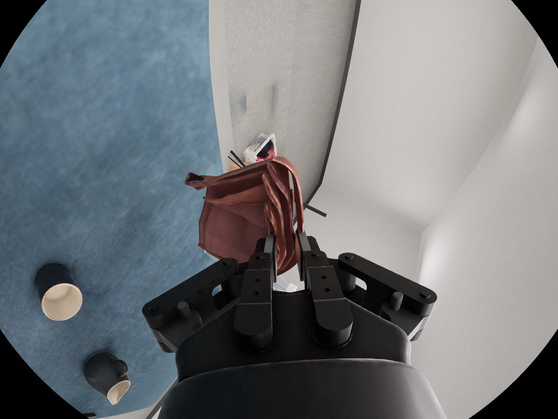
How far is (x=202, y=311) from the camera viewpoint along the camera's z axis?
0.300 ft

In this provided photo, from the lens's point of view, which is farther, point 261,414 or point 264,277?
point 264,277

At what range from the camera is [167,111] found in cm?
22.4

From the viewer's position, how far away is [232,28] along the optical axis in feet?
3.14

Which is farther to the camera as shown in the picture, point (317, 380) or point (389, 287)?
point (389, 287)

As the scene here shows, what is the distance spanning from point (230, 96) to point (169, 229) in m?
1.26

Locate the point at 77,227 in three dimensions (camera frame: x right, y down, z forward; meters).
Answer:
(-0.229, 0.020, 0.168)

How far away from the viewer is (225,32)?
938 mm

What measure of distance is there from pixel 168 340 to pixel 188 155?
0.28m

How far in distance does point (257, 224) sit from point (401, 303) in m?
0.13

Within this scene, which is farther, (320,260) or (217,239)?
(217,239)

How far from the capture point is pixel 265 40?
125.6cm

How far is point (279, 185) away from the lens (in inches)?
5.04

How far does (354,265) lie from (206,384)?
9.2 centimetres

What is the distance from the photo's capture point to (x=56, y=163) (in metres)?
0.12

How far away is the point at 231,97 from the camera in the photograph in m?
1.32

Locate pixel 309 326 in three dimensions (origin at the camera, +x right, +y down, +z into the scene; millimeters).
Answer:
(11, 42, 68)

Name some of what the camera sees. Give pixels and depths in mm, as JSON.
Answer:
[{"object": "black pitcher", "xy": [100, 371], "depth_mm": 196}, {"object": "small black cup", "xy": [49, 285], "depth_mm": 118}, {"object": "folded reddish-brown cloth", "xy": [256, 187], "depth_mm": 147}]
